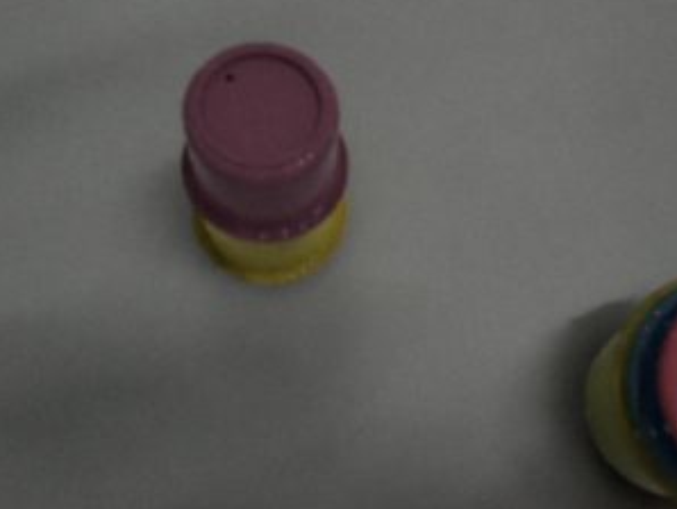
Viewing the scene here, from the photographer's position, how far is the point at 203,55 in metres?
0.300

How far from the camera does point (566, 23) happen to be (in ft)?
1.029

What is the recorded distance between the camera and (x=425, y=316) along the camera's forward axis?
0.860 feet

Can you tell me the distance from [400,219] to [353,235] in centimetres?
2.2

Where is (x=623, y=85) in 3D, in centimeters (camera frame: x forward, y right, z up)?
(30.4, 12.7, 7.3)

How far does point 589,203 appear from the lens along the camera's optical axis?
11.14 inches

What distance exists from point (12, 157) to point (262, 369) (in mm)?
143

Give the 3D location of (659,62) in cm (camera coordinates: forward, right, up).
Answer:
(30.9, 14.5, 8.3)

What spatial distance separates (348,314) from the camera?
0.261m

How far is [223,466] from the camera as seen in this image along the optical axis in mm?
237

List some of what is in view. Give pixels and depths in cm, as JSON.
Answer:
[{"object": "pink stacking cup", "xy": [260, 180], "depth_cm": 19.5}, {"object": "multicolour stacked cups", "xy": [630, 462], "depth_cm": 22.5}]

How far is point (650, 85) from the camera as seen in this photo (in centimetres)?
30.4

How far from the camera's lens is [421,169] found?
0.285 meters
